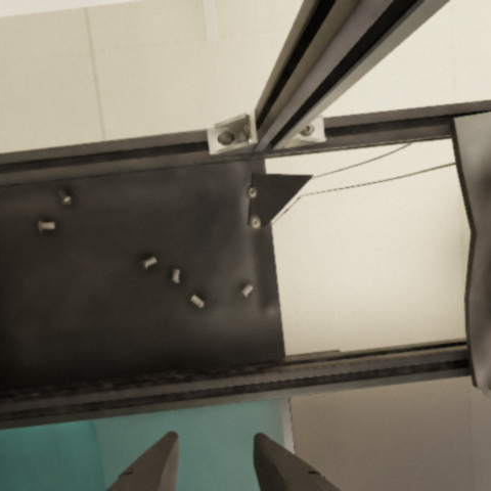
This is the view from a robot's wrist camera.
**Gripper-to-point at x=407, y=112 alignment offset, please. Tell me briefly.**
Just 12.6 centimetres right and 15.7 centimetres up.

**Straight-line distance, gripper fingertips to the point at x=140, y=189? Tell me briefly.**
roughly 17.4 centimetres

**tcp to the point at x=407, y=112 along the approach axis, how far
Tell me briefly.**
10.1 centimetres from the fingertips.

